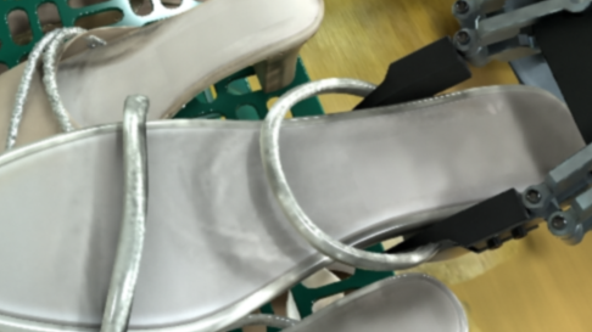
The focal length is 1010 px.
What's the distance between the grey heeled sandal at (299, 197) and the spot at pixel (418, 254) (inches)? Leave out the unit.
2.0
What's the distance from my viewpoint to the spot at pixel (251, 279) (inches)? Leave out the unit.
14.7
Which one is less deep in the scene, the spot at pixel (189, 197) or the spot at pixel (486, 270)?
spot at pixel (189, 197)
